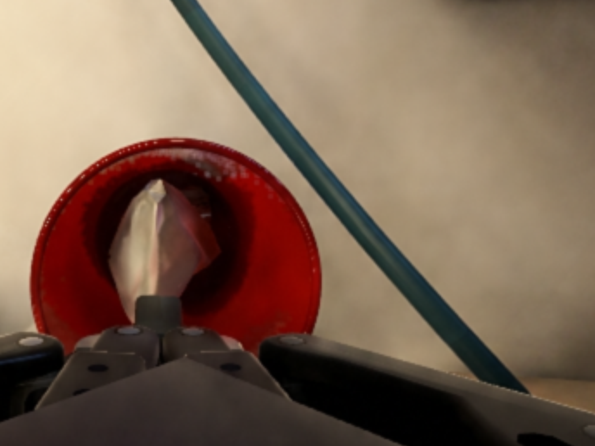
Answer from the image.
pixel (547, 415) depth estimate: 8.8 centimetres
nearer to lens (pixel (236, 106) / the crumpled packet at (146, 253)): the crumpled packet at (146, 253)
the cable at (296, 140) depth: 19.9 centimetres
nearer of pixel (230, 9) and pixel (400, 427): pixel (400, 427)
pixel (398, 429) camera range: 9.6 centimetres
